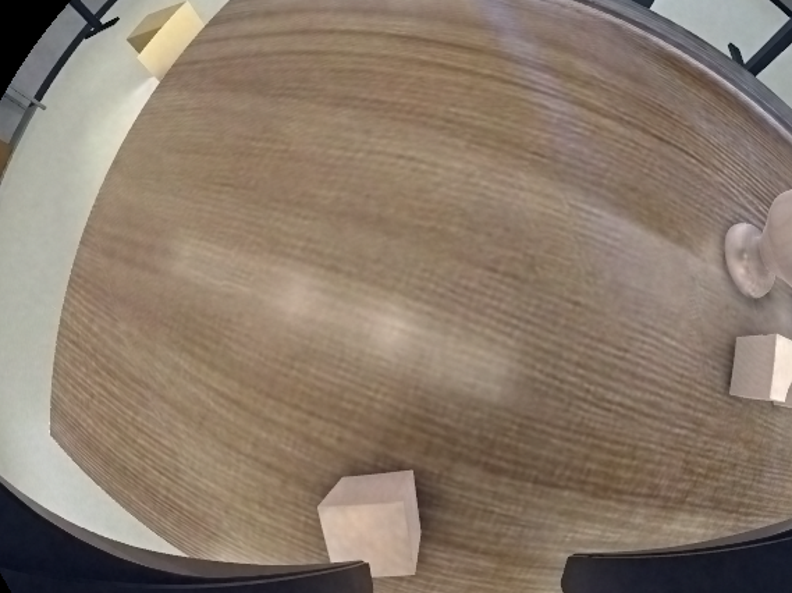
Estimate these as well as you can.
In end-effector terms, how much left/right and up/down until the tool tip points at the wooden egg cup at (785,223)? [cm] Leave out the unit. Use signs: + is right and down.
(13.7, -10.3)
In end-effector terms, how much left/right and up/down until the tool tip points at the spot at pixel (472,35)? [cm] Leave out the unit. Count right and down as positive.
(1.1, -21.5)
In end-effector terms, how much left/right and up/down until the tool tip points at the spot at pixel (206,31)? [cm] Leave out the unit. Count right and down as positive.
(-18.5, -27.7)
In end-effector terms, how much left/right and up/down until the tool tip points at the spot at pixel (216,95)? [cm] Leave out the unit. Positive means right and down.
(-14.0, -19.0)
